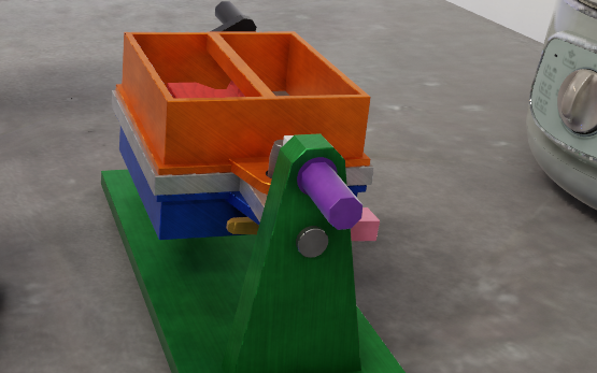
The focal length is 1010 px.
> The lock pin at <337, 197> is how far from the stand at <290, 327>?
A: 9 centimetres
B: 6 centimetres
A
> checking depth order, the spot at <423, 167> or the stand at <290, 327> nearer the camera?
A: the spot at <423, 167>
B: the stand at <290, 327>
B
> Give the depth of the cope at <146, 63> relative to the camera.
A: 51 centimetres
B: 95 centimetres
A
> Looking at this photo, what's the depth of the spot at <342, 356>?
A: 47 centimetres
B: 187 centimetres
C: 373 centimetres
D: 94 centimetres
A
